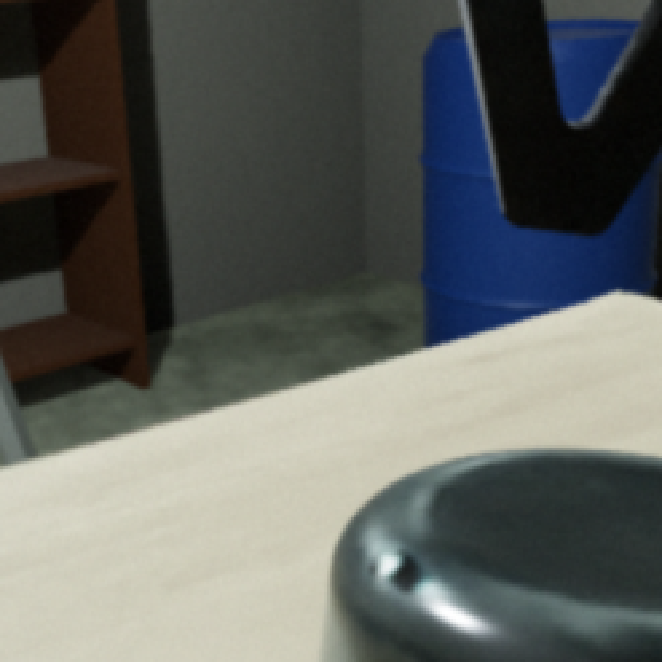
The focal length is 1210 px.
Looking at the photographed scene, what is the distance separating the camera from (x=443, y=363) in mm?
339

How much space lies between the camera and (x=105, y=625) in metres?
0.221

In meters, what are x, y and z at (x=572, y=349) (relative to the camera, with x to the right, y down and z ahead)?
(0.068, 0.006, 0.348)

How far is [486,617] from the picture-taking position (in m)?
0.117

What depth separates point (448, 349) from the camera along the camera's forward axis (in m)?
0.348

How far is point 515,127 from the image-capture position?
0.558ft

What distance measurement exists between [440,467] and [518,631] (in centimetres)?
4.0

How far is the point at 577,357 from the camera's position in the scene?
34.2 centimetres

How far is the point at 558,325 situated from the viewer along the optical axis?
0.365m

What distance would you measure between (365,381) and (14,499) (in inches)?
4.09

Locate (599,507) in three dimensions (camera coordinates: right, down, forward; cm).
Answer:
(3.1, 2.1, 14.4)

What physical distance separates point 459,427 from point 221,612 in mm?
97

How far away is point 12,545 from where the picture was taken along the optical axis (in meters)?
0.248

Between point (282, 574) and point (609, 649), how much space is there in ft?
0.432

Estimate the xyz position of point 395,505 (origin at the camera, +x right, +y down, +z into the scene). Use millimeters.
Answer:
(7, 20, 141)

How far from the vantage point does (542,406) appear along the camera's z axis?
31.3cm

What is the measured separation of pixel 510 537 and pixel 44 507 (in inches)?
6.11
